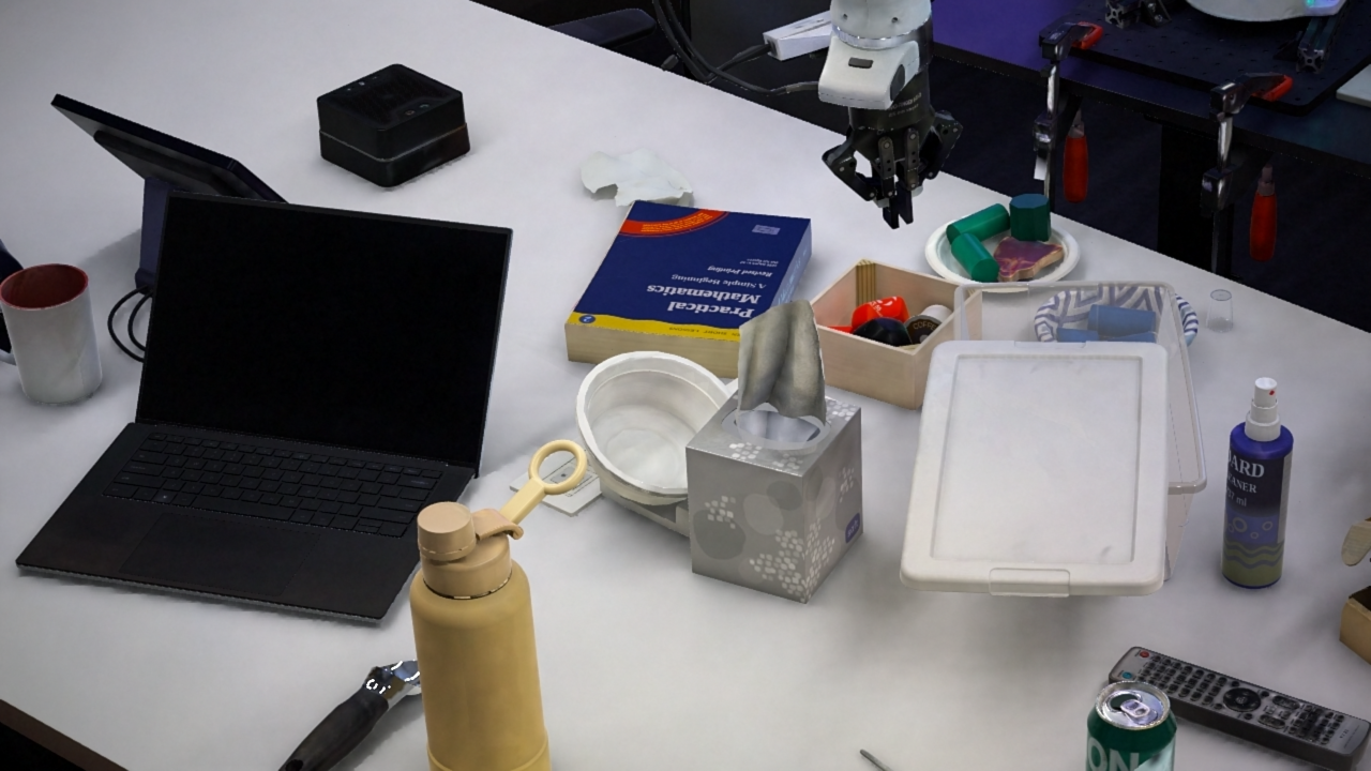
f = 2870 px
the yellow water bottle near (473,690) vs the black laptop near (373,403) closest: The yellow water bottle.
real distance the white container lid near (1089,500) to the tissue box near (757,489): 0.3m.
